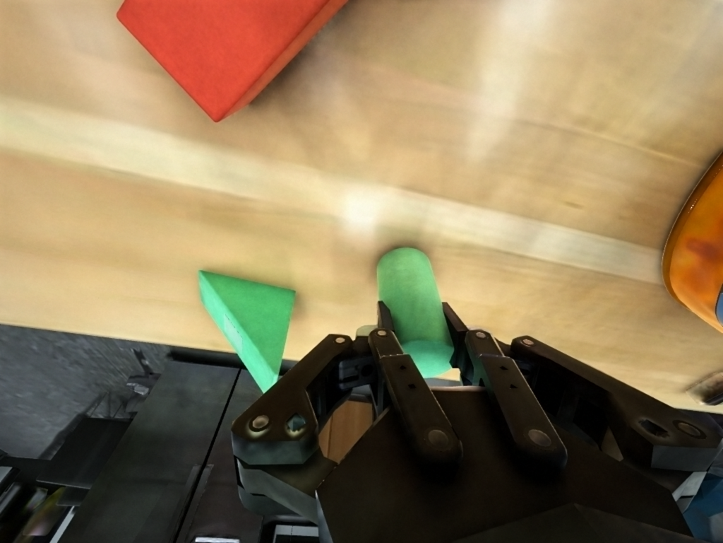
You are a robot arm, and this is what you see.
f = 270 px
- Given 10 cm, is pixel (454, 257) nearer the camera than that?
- no
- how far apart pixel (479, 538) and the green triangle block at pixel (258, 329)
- approx. 17 cm
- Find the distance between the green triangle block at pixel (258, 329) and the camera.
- approx. 18 cm
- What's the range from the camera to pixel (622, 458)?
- approx. 8 cm
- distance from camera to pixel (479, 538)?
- approx. 4 cm
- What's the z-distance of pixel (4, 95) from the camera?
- approx. 13 cm
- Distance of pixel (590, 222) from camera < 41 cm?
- yes
